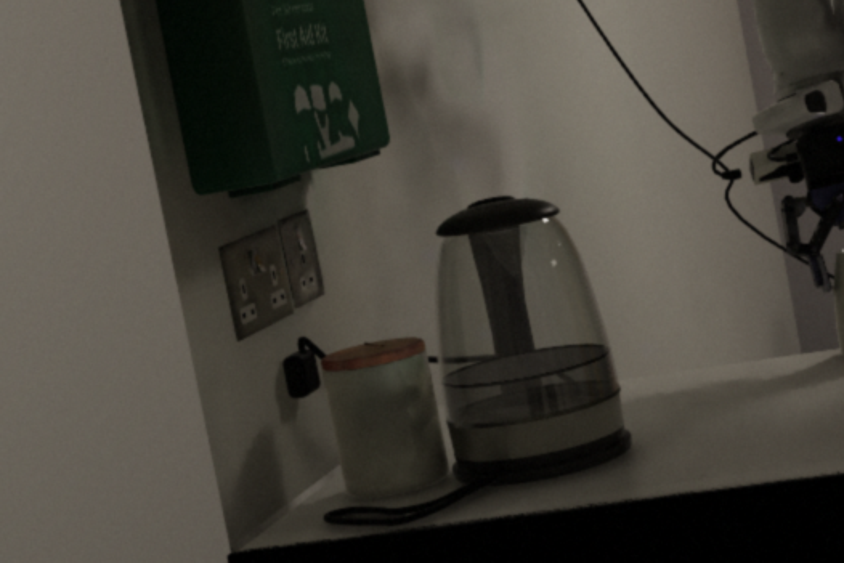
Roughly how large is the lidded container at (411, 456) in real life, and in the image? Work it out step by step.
True size ≈ 11.8 cm
Opposite edges: (375, 365), (400, 493)
Apparent size = sqrt((400 - 375)^2 + (493 - 365)^2) = 130 px
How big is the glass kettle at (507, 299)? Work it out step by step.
True size ≈ 23.2 cm
Opposite edges: (484, 198), (544, 453)
Apparent size = sqrt((544 - 484)^2 + (453 - 198)^2) = 262 px
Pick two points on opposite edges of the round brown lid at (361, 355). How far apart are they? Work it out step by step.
True size ≈ 9.6 cm
Opposite edges: (320, 364), (425, 343)
Apparent size = sqrt((425 - 320)^2 + (364 - 343)^2) = 107 px
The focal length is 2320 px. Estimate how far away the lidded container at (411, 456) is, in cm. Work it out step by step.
Distance = focal length * true size / apparent size = 2320 * 11.8 / 130 = 210.6 cm
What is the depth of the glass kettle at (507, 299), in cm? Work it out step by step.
Distance = focal length * true size / apparent size = 2320 * 23.2 / 262 = 205.4 cm
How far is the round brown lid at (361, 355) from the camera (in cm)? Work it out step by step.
Distance = focal length * true size / apparent size = 2320 * 9.6 / 107 = 208.1 cm
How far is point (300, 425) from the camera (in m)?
2.173
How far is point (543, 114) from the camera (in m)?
3.262
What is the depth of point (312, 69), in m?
2.123
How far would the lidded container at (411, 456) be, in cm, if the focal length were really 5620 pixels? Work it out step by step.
Distance = focal length * true size / apparent size = 5620 * 11.8 / 130 = 510.1 cm
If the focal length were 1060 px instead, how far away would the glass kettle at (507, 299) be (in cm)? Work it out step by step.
Distance = focal length * true size / apparent size = 1060 * 23.2 / 262 = 93.9 cm
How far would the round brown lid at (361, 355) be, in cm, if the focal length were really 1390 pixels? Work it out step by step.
Distance = focal length * true size / apparent size = 1390 * 9.6 / 107 = 124.7 cm
